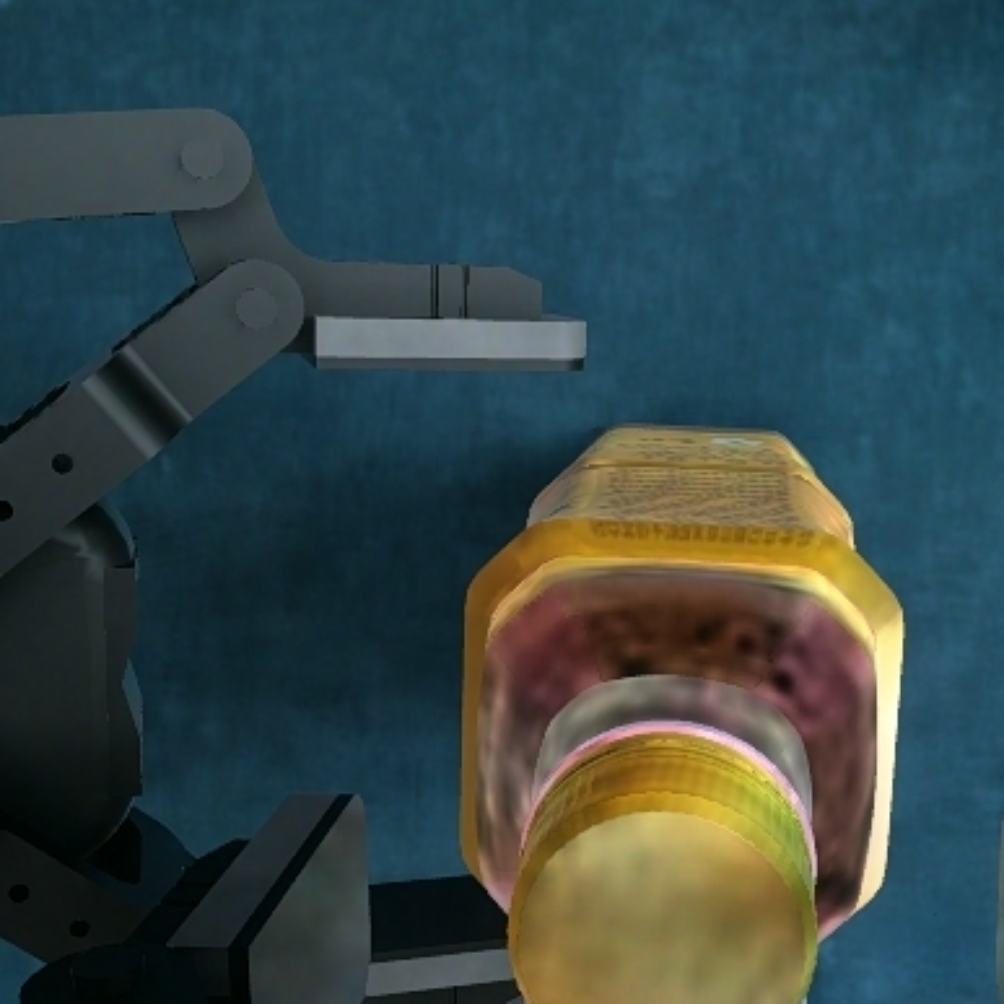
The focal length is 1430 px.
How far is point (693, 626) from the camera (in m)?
0.177
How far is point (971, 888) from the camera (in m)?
0.345
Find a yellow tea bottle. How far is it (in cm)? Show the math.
Position in the image: (649, 530)
Opposite edges: (464, 661), (899, 694)
Apparent size = √((899 − 464)² + (694 − 661)²) = 436 px
Real size ≈ 6.0 cm
Distance from the camera = focal length × real size ÷ apparent size = 1430 × 6.0 ÷ 436 = 19.7 cm
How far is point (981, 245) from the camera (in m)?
0.319
